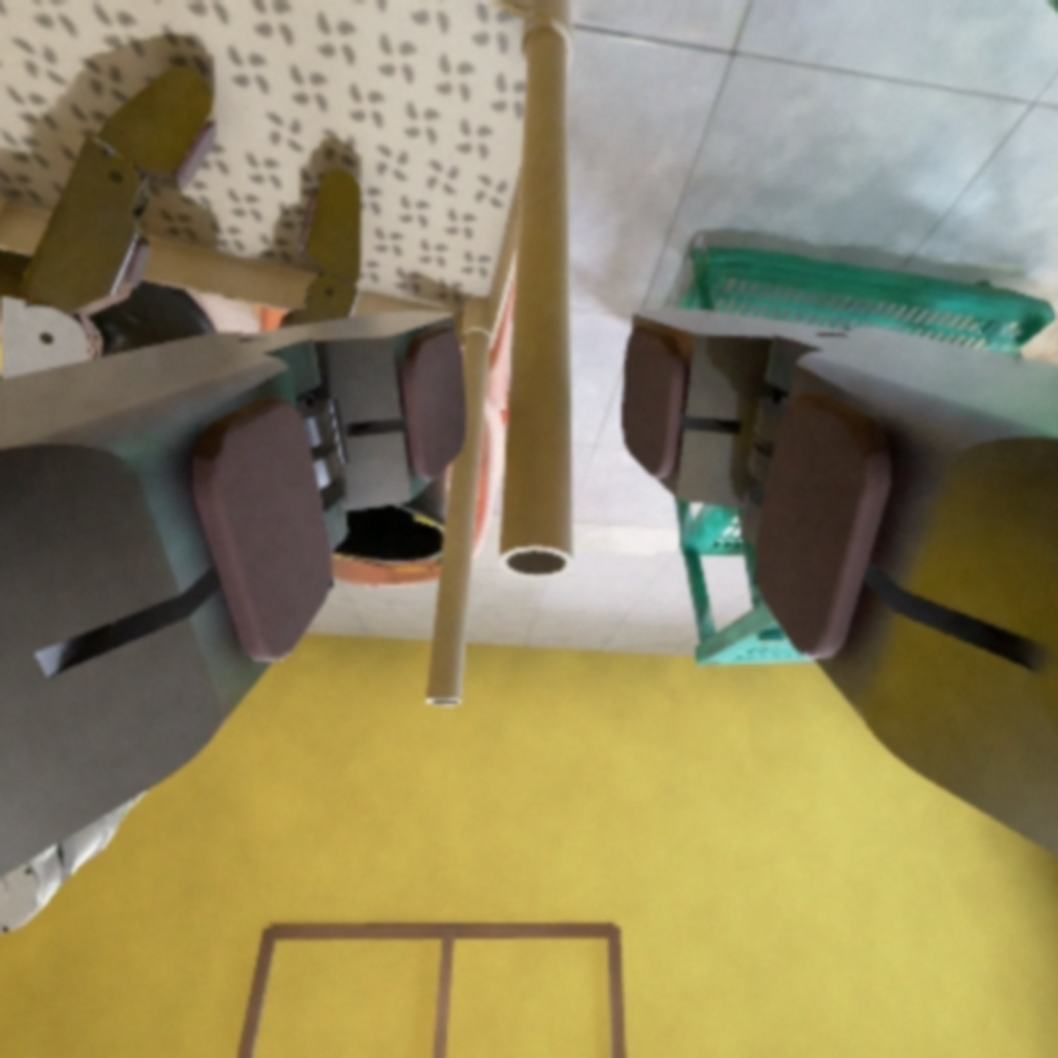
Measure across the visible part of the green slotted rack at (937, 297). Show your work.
Actual size ≈ 60.1 cm
Edge pixels: (693, 274), (1048, 325)
Size in pixels = sqrt((1048 - 693)^2 + (325 - 274)^2) = 359 px
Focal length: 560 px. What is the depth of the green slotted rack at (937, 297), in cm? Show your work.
Depth = focal length * actual size / size in pixels = 560 * 60.1 / 359 = 93.7 cm
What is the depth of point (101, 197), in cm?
25.3
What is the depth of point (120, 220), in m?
0.26
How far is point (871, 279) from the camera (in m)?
0.88
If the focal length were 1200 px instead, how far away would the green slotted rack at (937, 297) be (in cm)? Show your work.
Depth = focal length * actual size / size in pixels = 1200 * 60.1 / 359 = 200.9 cm
